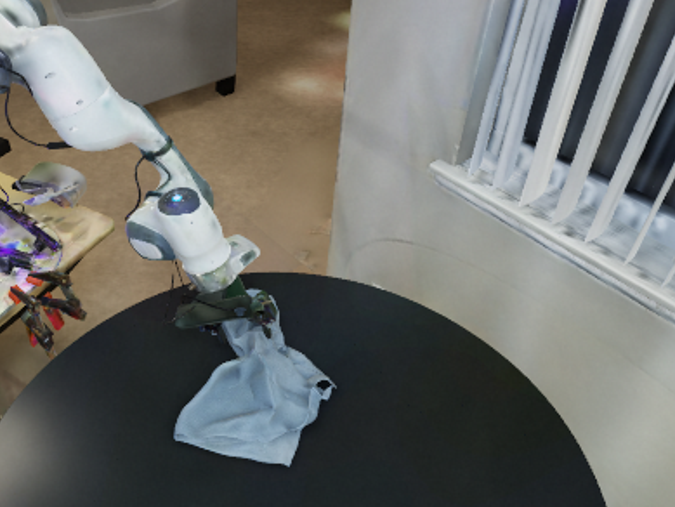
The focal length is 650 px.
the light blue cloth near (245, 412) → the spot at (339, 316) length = 31.9 cm
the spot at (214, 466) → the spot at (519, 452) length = 53.9 cm
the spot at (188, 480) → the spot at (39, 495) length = 24.9 cm
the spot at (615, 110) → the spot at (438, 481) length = 84.8 cm
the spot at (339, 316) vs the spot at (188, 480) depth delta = 31.7 cm
